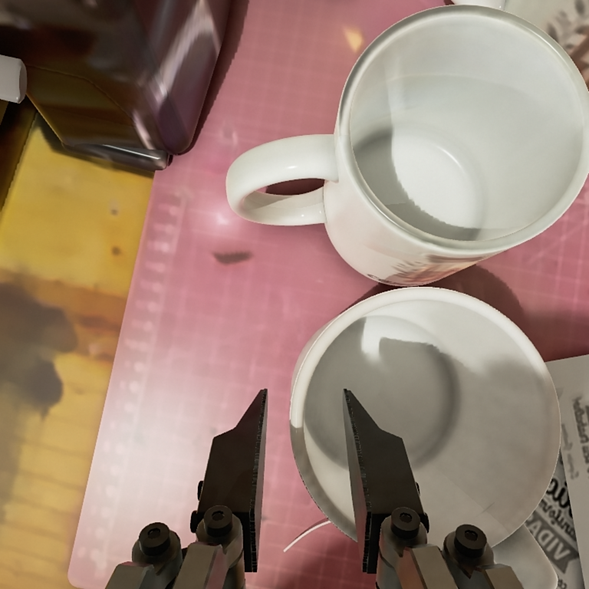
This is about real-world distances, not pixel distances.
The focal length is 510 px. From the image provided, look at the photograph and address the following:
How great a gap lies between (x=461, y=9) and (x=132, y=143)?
16.0 centimetres

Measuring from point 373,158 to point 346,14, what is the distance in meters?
0.082

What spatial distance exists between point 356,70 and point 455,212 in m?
0.112

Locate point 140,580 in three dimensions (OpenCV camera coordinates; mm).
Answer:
(-28, 52, 92)

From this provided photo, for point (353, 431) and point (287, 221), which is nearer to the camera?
point (353, 431)

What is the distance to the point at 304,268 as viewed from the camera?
25.7cm

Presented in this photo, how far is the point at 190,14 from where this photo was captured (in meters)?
0.224

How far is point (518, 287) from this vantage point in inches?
10.09

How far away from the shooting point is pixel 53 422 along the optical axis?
9.91 inches

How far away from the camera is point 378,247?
0.624 ft

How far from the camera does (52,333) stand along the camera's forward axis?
25.6cm

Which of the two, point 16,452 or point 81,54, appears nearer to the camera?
point 81,54

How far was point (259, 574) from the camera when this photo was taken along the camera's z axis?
9.55 inches

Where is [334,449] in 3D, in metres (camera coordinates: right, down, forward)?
(0.019, 0.073, 0.241)

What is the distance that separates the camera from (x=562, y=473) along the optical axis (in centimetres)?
24.6

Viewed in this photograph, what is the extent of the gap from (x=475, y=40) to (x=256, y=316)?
150 millimetres

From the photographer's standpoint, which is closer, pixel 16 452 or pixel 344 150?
pixel 344 150

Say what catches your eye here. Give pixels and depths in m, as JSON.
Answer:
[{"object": "white mug", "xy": [439, 194], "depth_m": 0.254}, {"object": "dark case", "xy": [113, 154], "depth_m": 0.258}]
